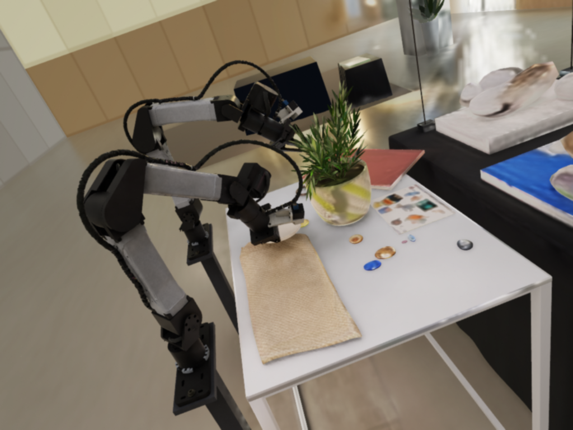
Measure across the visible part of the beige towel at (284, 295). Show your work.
True span ~ 20.6 cm
Edges: (248, 305), (332, 282)
Apparent span = sqrt((332 - 248)**2 + (305 - 282)**2) = 87 px
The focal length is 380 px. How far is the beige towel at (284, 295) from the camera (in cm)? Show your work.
Depth = focal length * true span / apparent span = 380 * 20.6 / 87 = 90.0 cm
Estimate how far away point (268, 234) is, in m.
0.922
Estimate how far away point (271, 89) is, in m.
1.058
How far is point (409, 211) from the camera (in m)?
1.053
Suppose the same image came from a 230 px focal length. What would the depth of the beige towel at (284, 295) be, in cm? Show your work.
Depth = focal length * true span / apparent span = 230 * 20.6 / 87 = 54.5 cm
